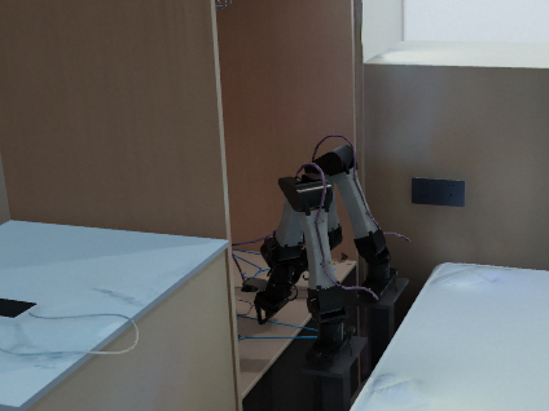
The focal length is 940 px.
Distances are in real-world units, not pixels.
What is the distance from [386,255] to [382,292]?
121mm

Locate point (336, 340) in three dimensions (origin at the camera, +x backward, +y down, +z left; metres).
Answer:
(-2.317, 0.334, -0.152)

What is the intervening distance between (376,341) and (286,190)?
25.99 inches

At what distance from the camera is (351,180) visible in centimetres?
264.7

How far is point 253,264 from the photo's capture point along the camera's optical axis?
307.1cm

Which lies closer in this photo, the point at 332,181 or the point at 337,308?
the point at 337,308

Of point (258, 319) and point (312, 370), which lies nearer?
point (312, 370)

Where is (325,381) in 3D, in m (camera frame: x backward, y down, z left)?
(-2.359, 0.445, -0.128)

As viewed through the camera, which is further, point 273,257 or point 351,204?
point 351,204

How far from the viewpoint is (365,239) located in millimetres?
2663

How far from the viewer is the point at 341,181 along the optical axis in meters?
2.653

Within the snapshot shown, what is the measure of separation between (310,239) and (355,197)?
39.1 cm

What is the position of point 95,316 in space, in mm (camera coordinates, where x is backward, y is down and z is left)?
(-1732, 202, 327)

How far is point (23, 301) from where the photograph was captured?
1802mm

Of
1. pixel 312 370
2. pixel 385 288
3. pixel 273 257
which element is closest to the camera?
pixel 312 370

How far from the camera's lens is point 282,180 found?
7.698 ft

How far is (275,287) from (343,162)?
40.0 cm

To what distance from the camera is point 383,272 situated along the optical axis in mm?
2660

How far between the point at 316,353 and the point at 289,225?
0.345 metres

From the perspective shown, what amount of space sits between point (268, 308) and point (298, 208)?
15.98 inches

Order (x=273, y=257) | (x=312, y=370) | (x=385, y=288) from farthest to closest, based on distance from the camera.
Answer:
(x=385, y=288) > (x=273, y=257) > (x=312, y=370)

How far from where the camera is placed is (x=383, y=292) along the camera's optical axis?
8.867ft

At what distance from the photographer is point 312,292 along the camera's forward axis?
2.322 m
